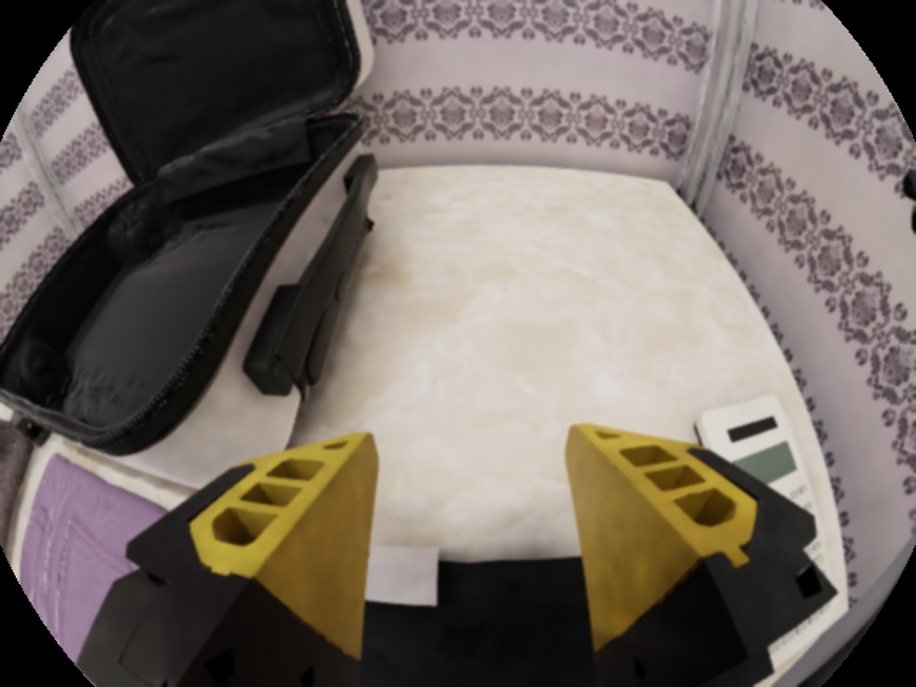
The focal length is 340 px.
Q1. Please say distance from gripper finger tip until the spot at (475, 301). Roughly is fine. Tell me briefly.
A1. About 16cm straight-line.

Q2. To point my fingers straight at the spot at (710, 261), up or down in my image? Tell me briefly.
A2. Nudge it up.

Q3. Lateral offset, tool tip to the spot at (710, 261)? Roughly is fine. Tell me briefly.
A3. For the spot at (710, 261): 25cm to the right.

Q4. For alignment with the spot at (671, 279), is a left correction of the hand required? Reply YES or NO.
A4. NO

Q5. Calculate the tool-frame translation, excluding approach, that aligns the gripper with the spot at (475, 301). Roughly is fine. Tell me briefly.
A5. Shift 1cm to the right and 2cm down.

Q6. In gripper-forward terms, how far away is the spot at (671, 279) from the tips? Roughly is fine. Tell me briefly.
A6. 18cm forward.

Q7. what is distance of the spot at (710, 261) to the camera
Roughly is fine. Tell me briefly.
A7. Around 28cm.

